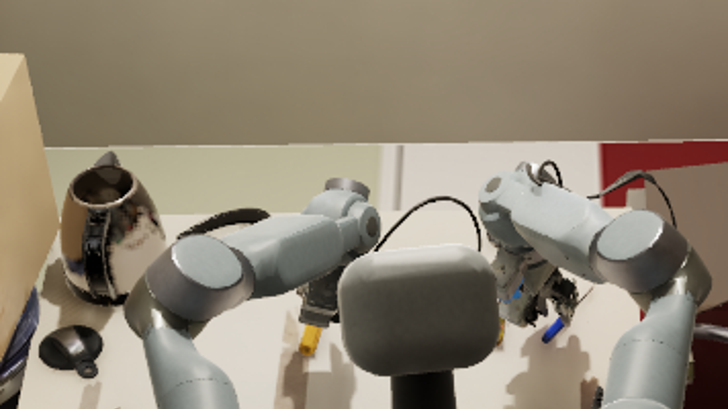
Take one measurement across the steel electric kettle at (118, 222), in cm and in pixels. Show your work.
Physical size ≈ 17.3 cm
Endpoints: (63, 273), (149, 195)
Size in the image = √((149 − 63)² + (273 − 195)²) = 116 px
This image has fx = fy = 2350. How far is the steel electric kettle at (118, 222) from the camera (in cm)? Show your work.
Distance from the camera = focal length × physical size / size in the image = 2350 × 17.3 / 116 = 350.5 cm
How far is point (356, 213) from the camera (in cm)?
291.9
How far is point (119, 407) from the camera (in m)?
3.17
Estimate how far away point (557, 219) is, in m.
2.85
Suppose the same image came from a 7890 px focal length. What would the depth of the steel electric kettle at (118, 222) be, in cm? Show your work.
Distance from the camera = focal length × physical size / size in the image = 7890 × 17.3 / 116 = 1176.7 cm
